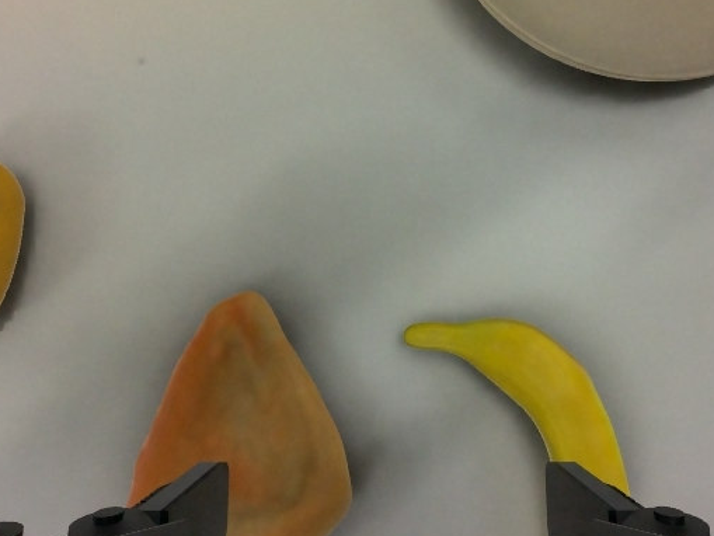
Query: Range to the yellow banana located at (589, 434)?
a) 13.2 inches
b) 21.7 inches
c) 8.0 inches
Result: c)
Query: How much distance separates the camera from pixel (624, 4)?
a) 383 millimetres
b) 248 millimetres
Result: b)
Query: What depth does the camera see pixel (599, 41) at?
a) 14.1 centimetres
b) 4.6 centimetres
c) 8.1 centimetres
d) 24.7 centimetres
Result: d)
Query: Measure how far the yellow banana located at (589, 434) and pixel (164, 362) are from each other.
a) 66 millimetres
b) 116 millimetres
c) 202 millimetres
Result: c)
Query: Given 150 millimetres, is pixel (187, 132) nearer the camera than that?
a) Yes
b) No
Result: b)
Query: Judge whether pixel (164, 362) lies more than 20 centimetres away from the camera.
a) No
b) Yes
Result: b)
